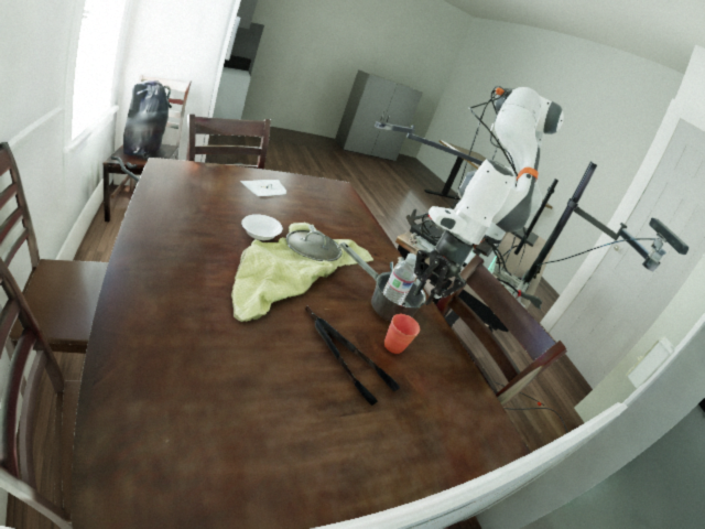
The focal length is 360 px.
[request] Check if the clear water bottle at <397, 293> is closer to camera than the steel pot lid at <296, 239>. Answer yes or no.
[reply] Yes.
[request] Check if the chair at <57, 516> is closer to camera than the green towel at <272, 280>. Answer yes or no.
[reply] Yes.
[request] Check if the orange cup at <392, 344> is closer to camera than pixel <166, 162>. Answer yes or no.
[reply] Yes.
[request] Check if pixel <400, 487> is closer to camera than pixel <251, 358>. Answer yes or no.
[reply] Yes.
[request] Pixel <136, 366> is how far from the camera (cm)?
[reply] About 61.3 centimeters.
